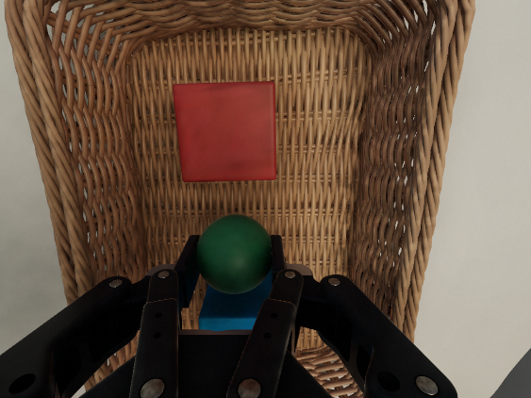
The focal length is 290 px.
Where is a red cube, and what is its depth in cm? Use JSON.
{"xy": [213, 147], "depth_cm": 14.7}
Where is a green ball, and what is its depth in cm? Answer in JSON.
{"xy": [243, 259], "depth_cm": 14.8}
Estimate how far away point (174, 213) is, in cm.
21.2
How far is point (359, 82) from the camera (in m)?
0.187
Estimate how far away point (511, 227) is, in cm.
22.3
